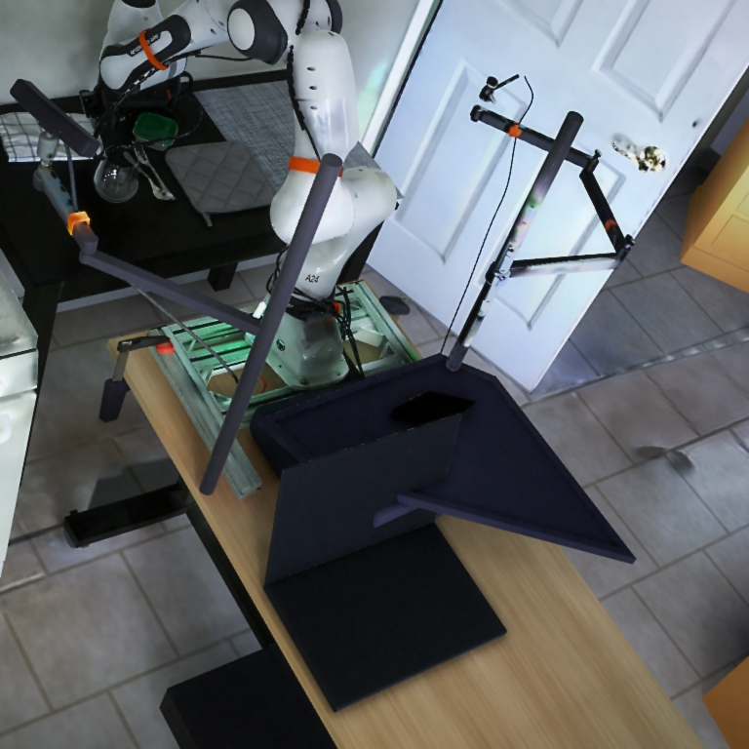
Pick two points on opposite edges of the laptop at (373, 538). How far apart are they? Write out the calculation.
True size ≈ 40.3 cm
Opposite edges: (345, 449), (416, 675)
Apparent size = √((416 − 345)² + (675 − 449)²) = 237 px
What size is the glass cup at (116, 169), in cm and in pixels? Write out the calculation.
True size ≈ 11.7 cm
Opposite edges: (115, 202), (117, 145)
Apparent size = √((117 − 115)² + (202 − 145)²) = 57 px
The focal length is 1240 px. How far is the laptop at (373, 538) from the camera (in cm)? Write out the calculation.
Depth = focal length × true size ÷ apparent size = 1240 × 40.3 ÷ 237 = 210.9 cm
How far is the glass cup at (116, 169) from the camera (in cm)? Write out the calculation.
Depth = focal length × true size ÷ apparent size = 1240 × 11.7 ÷ 57 = 254.5 cm
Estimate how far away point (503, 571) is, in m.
2.306
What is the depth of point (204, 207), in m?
2.651
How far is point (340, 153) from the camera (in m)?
2.135
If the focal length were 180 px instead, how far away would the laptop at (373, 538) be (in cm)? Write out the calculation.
Depth = focal length × true size ÷ apparent size = 180 × 40.3 ÷ 237 = 30.6 cm
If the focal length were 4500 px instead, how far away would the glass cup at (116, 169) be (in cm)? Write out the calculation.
Depth = focal length × true size ÷ apparent size = 4500 × 11.7 ÷ 57 = 923.7 cm
